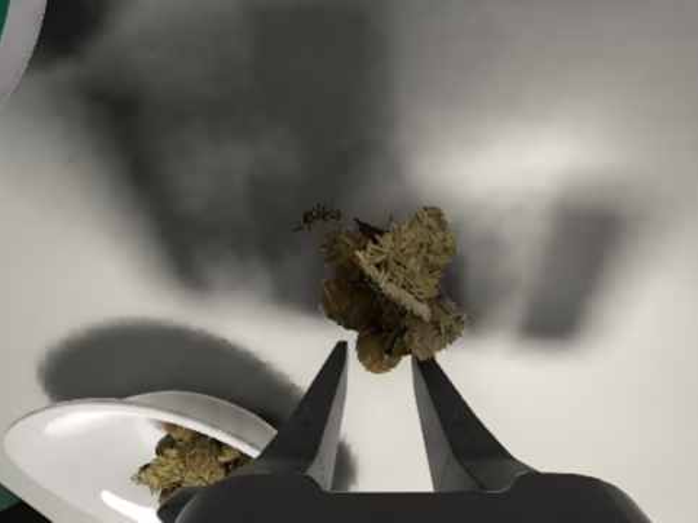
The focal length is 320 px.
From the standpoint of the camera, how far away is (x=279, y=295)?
0.496ft

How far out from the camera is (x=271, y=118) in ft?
0.36

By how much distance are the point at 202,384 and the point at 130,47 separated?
0.571 ft

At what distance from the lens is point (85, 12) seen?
10.4 centimetres

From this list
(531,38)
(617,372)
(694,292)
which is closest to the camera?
(531,38)

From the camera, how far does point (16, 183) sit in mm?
146

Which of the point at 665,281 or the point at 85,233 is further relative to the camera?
the point at 85,233

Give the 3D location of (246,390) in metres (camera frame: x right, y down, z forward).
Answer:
(-0.060, 0.078, 0.198)

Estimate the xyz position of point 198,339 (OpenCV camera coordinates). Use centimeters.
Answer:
(-8.0, 4.2, 18.0)

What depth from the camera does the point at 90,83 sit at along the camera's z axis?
11.6 cm

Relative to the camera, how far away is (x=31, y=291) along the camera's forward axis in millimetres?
185

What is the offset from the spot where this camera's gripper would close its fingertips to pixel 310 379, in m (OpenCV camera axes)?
(-0.035, 0.028, 0.041)

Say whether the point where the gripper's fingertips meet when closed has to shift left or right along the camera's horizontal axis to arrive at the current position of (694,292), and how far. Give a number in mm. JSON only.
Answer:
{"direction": "right", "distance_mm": 115}

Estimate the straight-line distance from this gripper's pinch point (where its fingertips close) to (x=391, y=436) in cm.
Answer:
9.1

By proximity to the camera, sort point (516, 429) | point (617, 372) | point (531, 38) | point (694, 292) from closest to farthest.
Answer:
1. point (531, 38)
2. point (694, 292)
3. point (617, 372)
4. point (516, 429)

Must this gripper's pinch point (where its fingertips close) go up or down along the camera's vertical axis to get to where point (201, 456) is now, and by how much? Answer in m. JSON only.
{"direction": "down", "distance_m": 0.075}

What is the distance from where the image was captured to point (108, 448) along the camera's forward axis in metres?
0.24

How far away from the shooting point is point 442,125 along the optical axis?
0.10 metres

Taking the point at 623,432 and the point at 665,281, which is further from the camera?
the point at 623,432

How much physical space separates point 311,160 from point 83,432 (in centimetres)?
24.3

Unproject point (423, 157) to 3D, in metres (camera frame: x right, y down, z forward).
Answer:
(0.026, -0.035, 0.105)

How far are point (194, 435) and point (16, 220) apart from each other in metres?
0.14

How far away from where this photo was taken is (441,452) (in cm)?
9.8

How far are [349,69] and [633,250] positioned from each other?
4.52 inches

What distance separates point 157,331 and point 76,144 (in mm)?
99

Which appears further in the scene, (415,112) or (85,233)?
(85,233)

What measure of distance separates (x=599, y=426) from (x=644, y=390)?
3.3 centimetres
